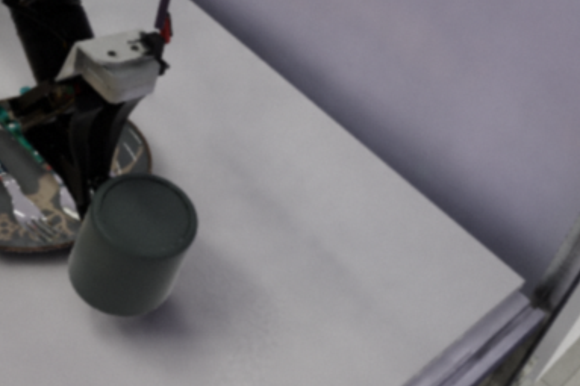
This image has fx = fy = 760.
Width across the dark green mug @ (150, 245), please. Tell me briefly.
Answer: The real width of the dark green mug @ (150, 245) is roughly 0.091 m.
